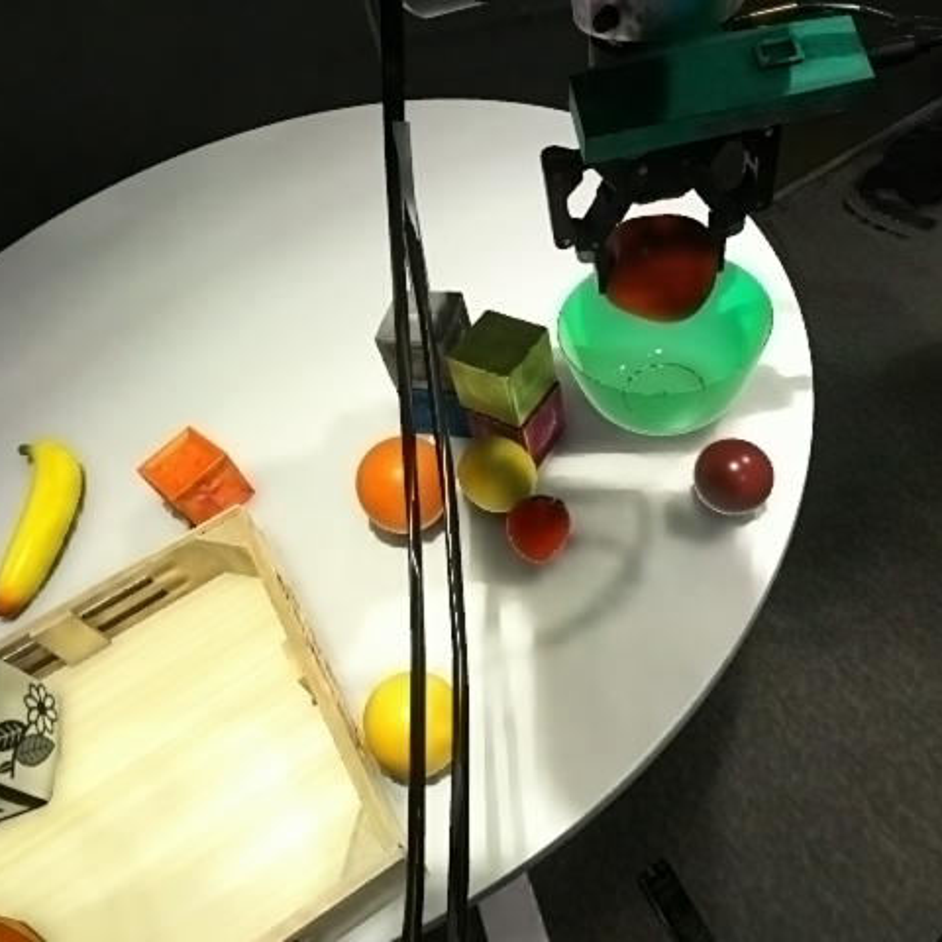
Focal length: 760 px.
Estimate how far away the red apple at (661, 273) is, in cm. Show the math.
Physical size ≈ 7.2 cm
Endpoints: (661, 214), (661, 323)
Apparent size = 323 − 214 = 109 px
Distance = focal length × physical size ÷ apparent size = 760 × 7.2 ÷ 109 = 50.2 cm
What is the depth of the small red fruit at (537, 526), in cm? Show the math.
Physical size ≈ 4.7 cm
Endpoints: (515, 549), (563, 501)
Apparent size = √((563 − 515)² + (549 − 501)²) = 68 px
Distance = focal length × physical size ÷ apparent size = 760 × 4.7 ÷ 68 = 52.5 cm
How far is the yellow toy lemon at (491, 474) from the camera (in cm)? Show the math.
Physical size ≈ 5.4 cm
Endpoints: (464, 492), (527, 453)
Apparent size = √((527 − 464)² + (492 − 453)²) = 74 px
Distance = focal length × physical size ÷ apparent size = 760 × 5.4 ÷ 74 = 55.5 cm
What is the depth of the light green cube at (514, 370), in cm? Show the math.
Physical size ≈ 7.9 cm
Endpoints: (453, 347), (551, 384)
Apparent size = √((551 − 453)² + (384 − 347)²) = 105 px
Distance = focal length × physical size ÷ apparent size = 760 × 7.9 ÷ 105 = 57.2 cm
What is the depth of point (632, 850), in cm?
108.8
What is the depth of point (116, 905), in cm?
45.2
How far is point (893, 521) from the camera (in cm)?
132.5
